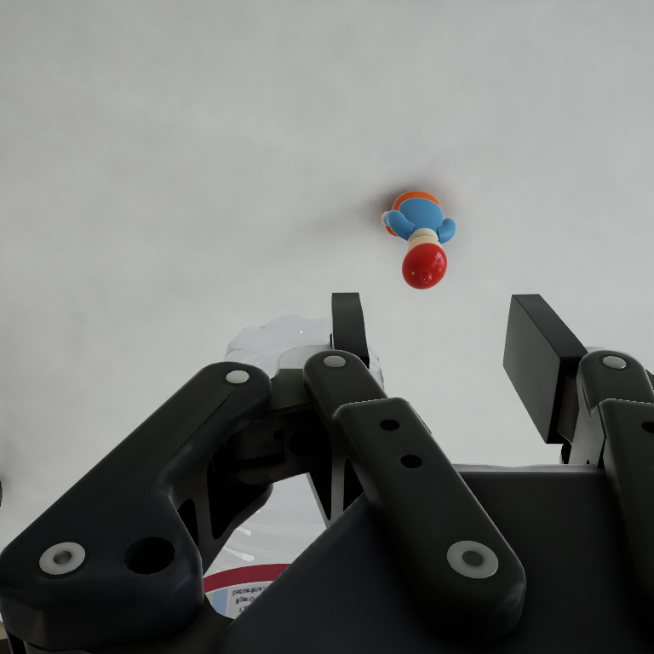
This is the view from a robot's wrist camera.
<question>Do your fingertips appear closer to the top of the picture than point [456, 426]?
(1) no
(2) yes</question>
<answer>2</answer>
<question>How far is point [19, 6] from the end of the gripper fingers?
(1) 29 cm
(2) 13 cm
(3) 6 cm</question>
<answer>2</answer>
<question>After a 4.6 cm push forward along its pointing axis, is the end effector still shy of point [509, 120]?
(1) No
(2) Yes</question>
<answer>1</answer>
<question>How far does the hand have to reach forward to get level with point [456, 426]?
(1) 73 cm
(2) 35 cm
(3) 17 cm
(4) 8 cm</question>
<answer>4</answer>
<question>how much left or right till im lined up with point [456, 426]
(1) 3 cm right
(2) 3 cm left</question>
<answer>1</answer>
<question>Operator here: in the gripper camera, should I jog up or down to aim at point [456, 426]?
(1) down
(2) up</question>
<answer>1</answer>
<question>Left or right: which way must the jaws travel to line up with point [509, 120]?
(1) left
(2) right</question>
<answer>2</answer>
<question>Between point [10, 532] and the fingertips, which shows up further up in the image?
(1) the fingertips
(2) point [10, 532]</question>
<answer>1</answer>
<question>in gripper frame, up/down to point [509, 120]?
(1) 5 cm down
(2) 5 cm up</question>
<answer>2</answer>
